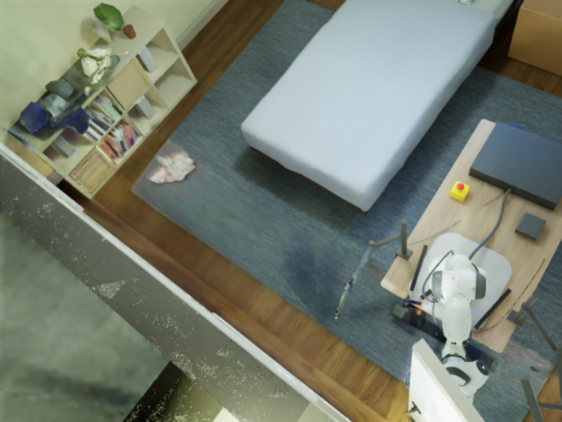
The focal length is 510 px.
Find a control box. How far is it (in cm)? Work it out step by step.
Pixel: (505, 146)
Endpoints: (510, 193), (535, 134)
Apparent size = √((535 − 510)² + (193 − 134)²) = 64 px
True size ≈ 36.7 cm
Depth = focal length × true size ÷ apparent size = 510 × 36.7 ÷ 64 = 292.5 cm
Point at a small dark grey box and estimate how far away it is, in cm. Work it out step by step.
Pixel: (527, 223)
Endpoints: (524, 237), (535, 215)
Apparent size = √((535 − 524)² + (237 − 215)²) = 25 px
True size ≈ 12.7 cm
Depth = focal length × true size ÷ apparent size = 510 × 12.7 ÷ 25 = 259.1 cm
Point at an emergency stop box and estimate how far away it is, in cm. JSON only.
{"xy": [457, 190], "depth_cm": 284.7}
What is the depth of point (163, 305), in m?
1.142
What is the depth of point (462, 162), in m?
2.982
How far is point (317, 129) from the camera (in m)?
3.552
